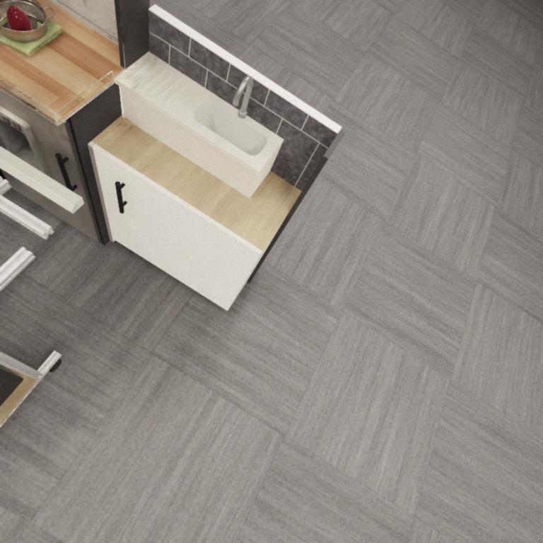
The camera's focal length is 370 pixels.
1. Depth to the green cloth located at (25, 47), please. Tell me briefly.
The camera is 75.1 cm from the green cloth located at (25, 47).
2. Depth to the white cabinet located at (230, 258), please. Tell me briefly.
The camera is 95.4 cm from the white cabinet located at (230, 258).
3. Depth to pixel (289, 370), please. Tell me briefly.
The camera is 127.6 cm from pixel (289, 370).
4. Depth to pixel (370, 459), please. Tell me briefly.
The camera is 123.6 cm from pixel (370, 459).
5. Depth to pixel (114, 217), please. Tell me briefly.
The camera is 110.5 cm from pixel (114, 217).
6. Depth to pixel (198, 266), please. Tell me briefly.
The camera is 109.2 cm from pixel (198, 266).
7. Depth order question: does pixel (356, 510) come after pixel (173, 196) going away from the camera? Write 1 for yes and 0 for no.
1
